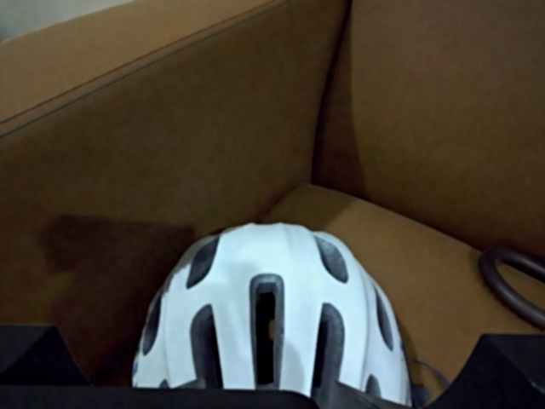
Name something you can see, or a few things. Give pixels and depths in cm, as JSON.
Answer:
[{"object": "dark u-shaped bar", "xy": [490, 260], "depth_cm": 36.3}]

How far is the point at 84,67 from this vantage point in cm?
17.5

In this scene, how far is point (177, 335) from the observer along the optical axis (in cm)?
19.4

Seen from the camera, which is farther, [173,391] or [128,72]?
[128,72]

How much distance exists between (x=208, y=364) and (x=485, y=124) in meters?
0.353

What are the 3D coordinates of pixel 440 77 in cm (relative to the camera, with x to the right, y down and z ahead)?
(18.2, -13.7, 33.5)

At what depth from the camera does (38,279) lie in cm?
19.2

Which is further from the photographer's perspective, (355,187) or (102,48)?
(355,187)

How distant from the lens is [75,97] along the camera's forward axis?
162 millimetres

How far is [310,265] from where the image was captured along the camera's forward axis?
0.223 m

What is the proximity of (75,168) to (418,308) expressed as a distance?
1.128 ft

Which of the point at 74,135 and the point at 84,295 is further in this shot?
the point at 84,295

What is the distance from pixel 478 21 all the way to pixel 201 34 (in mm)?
272

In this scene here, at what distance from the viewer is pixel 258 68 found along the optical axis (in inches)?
10.85

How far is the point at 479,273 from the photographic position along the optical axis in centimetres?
36.9

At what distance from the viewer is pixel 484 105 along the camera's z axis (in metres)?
0.324

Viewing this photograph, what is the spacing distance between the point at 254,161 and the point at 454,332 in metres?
0.276

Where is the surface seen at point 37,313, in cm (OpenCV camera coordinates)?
(-15.3, 7.1, 20.2)
